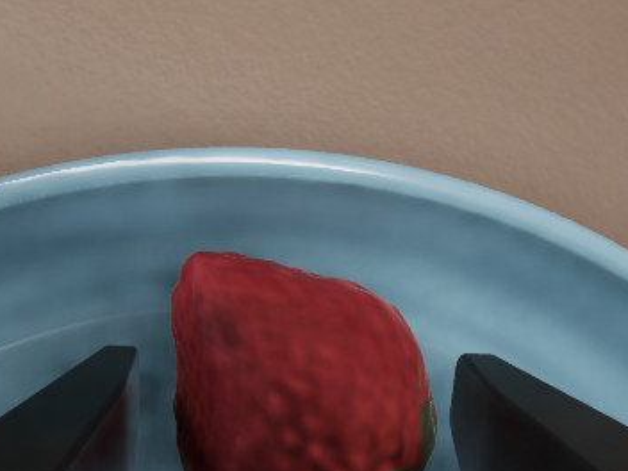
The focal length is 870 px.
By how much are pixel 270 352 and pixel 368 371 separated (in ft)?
0.036

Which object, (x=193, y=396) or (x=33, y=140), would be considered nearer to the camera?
(x=193, y=396)

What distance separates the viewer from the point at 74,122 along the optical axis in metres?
0.126

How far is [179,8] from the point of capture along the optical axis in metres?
0.131

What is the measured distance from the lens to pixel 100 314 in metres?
0.117

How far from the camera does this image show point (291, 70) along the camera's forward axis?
0.441 feet

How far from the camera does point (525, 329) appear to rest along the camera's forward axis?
4.88 inches

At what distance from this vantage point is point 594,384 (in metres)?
0.127

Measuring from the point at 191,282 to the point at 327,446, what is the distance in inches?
0.95

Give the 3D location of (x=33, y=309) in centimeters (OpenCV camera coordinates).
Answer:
(-3.7, 1.0, 11.3)

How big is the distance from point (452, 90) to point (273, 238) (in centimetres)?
4.5

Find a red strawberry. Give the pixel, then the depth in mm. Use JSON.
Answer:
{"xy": [313, 395], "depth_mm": 94}

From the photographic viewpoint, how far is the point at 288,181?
0.100 m

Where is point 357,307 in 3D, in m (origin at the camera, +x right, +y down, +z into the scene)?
(0.005, 0.008, 0.099)

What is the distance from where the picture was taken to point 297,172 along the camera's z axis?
99 millimetres
